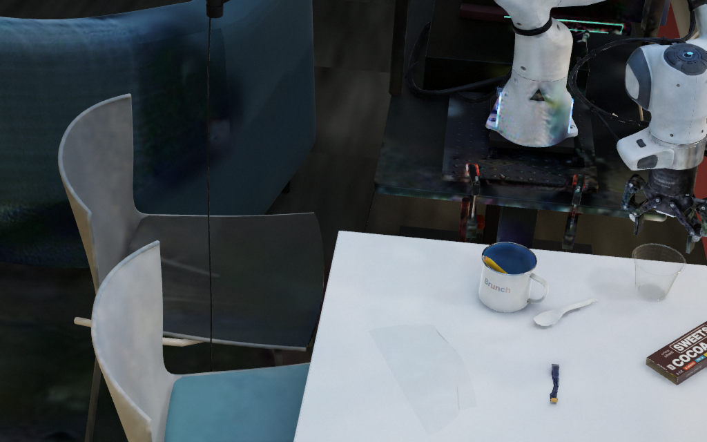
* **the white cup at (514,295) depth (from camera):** 198 cm
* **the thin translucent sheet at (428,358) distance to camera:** 189 cm
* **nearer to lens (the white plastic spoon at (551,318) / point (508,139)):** the white plastic spoon at (551,318)
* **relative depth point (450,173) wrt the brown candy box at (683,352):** 35 cm
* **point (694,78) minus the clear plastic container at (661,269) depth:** -41 cm
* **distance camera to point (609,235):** 344 cm
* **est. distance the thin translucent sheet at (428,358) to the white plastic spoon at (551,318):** 25 cm
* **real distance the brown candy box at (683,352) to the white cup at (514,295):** 30 cm
